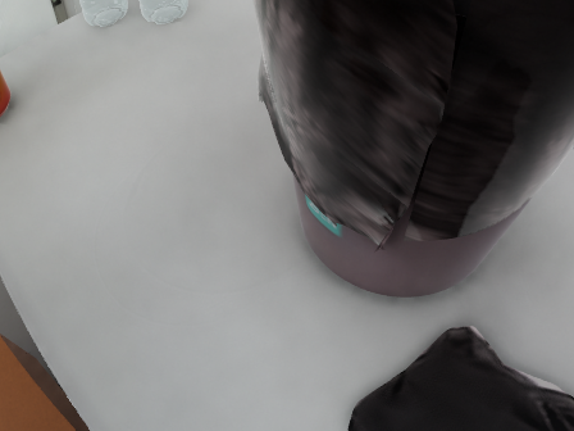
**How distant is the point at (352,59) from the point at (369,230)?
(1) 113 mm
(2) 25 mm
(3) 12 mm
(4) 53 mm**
1

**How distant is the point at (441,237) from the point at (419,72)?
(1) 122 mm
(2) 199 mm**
1

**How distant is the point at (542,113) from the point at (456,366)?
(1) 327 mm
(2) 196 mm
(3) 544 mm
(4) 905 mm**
2

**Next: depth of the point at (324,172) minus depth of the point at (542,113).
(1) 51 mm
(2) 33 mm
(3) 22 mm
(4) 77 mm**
4

